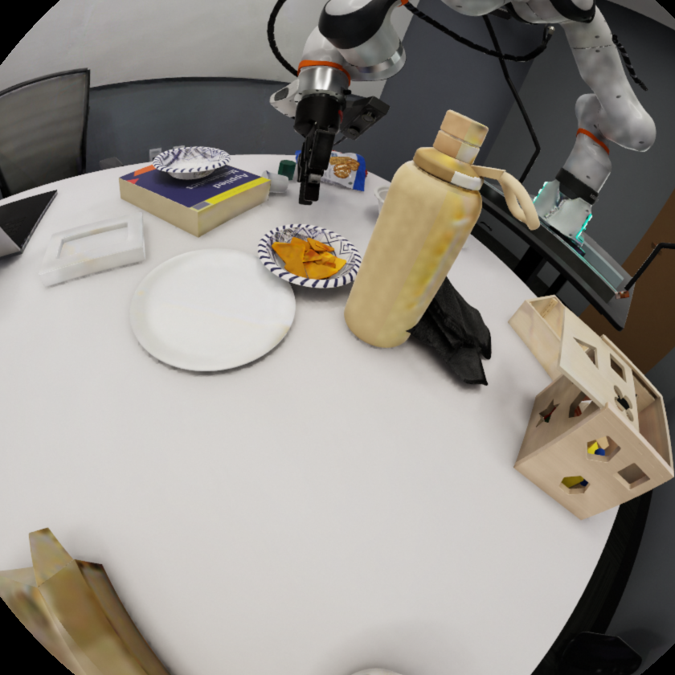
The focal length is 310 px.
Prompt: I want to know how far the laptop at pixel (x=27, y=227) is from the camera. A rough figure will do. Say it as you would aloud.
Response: Thirty-three centimetres.

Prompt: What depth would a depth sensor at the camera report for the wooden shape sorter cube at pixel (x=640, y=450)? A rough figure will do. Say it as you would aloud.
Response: Seventeen centimetres.

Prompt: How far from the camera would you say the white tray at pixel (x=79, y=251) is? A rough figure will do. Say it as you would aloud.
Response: Thirty-two centimetres.

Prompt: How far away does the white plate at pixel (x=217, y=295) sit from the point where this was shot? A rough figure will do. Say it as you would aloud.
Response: Thirty-five centimetres.

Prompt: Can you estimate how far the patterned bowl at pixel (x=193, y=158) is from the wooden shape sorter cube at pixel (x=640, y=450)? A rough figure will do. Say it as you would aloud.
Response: Eighty centimetres.

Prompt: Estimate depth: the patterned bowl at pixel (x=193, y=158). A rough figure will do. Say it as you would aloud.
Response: Forty-nine centimetres.

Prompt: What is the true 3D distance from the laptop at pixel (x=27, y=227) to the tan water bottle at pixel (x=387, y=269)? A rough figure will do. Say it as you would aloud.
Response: Sixty-three centimetres.

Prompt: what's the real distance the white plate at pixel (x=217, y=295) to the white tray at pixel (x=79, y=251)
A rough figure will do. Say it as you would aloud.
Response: Twenty-four centimetres.

